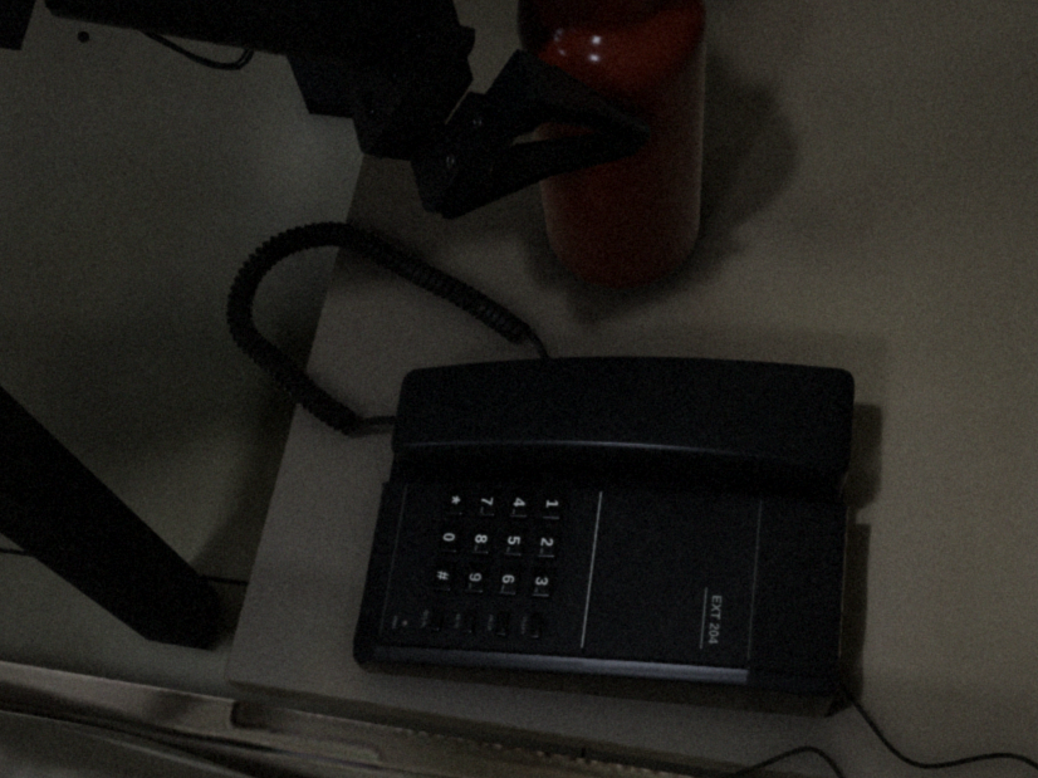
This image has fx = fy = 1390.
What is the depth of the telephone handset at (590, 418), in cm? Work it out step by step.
Physical size ≈ 18.9 cm
Edge pixels: (397, 405), (851, 436)
Apparent size = √((851 - 397)² + (436 - 405)²) = 455 px
Depth = focal length · physical size / apparent size = 1390 · 18.9 / 455 = 57.7 cm
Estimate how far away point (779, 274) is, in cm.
65.3
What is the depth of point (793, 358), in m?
0.637
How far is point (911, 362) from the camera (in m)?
0.632
